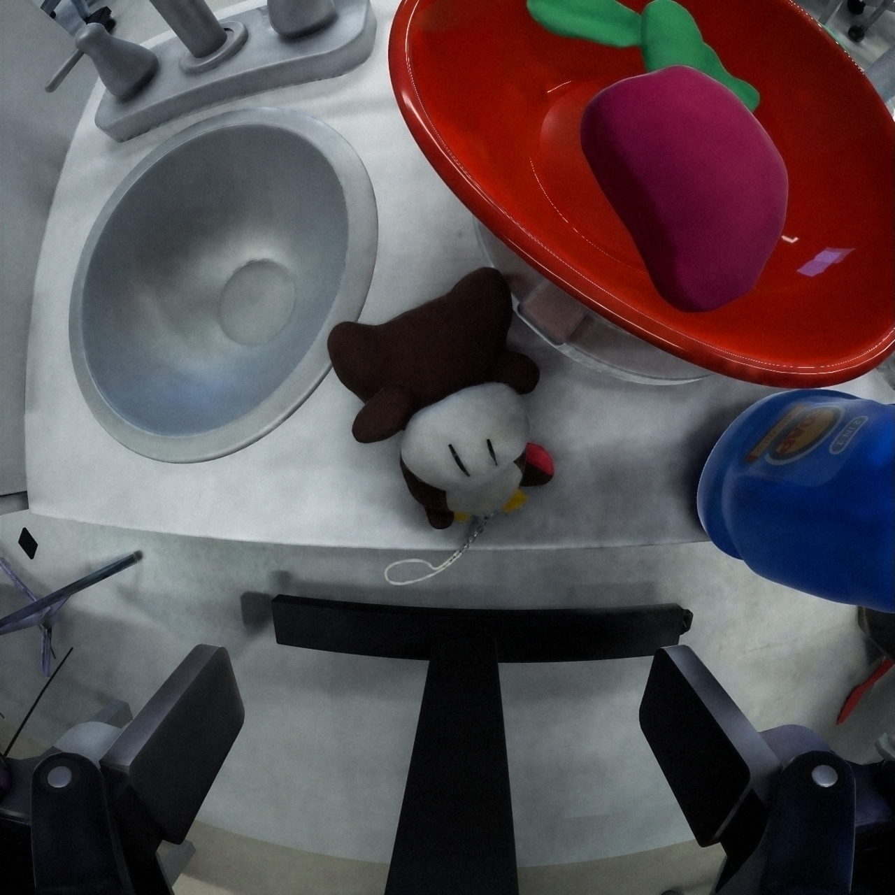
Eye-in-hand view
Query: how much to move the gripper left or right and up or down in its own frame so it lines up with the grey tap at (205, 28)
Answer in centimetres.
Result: Left: 10.7 cm; up: 22.8 cm
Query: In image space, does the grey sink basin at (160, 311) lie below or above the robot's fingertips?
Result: Above
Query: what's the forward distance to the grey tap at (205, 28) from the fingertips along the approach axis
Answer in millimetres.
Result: 60 mm
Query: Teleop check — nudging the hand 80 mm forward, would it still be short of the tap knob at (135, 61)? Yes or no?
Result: No
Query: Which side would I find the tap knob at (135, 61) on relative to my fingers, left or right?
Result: Left
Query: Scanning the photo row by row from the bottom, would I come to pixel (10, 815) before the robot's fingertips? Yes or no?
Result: Yes
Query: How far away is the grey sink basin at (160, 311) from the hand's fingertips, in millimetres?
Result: 228 mm
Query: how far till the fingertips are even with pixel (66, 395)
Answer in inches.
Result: 3.2 in
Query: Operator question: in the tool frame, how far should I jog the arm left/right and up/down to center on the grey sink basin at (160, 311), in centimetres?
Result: Left: 15.7 cm; up: 10.3 cm
